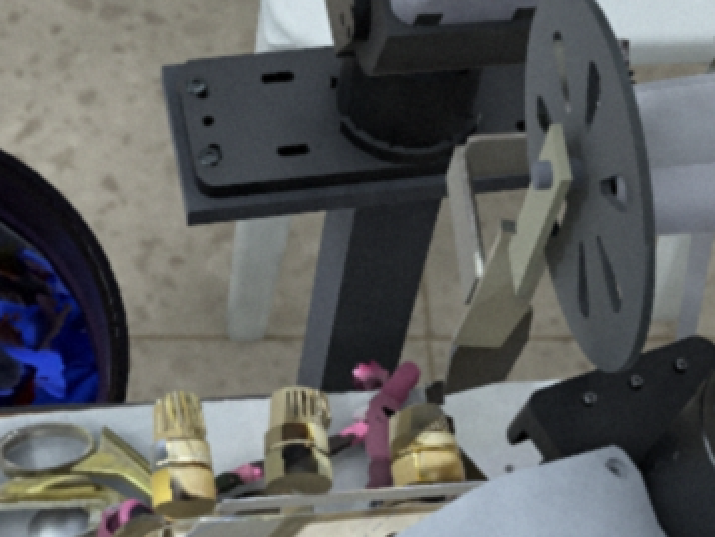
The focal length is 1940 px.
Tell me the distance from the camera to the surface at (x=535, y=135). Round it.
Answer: roughly 0.48 m
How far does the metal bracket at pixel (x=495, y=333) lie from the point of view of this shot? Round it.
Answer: roughly 0.59 m
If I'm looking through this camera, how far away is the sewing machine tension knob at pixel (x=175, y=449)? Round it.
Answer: roughly 0.58 m
